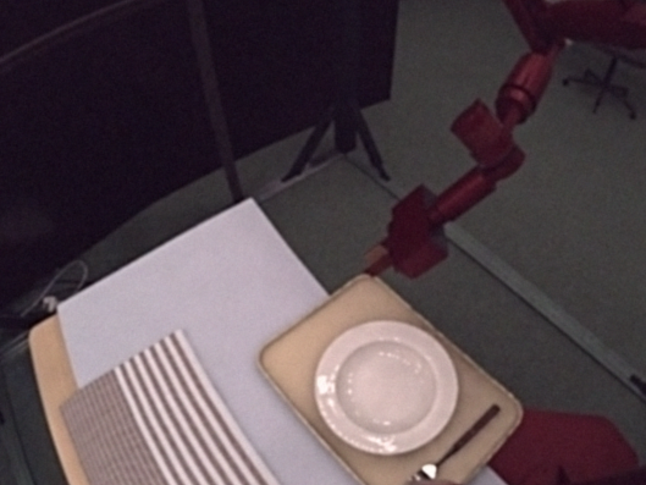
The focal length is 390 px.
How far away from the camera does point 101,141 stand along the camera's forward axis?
1.390 meters

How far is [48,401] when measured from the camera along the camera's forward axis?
1.943 ft

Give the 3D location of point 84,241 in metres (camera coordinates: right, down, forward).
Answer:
(-1.095, 0.017, 1.577)

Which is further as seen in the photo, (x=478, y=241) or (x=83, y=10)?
(x=478, y=241)

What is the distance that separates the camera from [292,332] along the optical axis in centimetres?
65.5

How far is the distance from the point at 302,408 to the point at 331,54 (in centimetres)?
170.2

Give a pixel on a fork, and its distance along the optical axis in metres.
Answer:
(430, 469), 0.495 metres

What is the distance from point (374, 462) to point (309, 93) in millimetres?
1764

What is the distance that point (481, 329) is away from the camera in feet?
4.309

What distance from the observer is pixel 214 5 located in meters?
1.295

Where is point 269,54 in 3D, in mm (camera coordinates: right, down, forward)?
(-259, -839, 1615)

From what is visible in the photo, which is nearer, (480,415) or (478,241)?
(480,415)

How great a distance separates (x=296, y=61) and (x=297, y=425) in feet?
5.328

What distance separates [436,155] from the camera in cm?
189.8

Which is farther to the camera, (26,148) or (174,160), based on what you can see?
(174,160)

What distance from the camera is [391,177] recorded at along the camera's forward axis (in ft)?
5.848

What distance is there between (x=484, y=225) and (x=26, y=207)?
1945 millimetres

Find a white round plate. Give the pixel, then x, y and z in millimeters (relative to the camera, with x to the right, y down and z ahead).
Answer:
(404, 401), at (120, 246, 560)

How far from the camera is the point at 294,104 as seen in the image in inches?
74.93
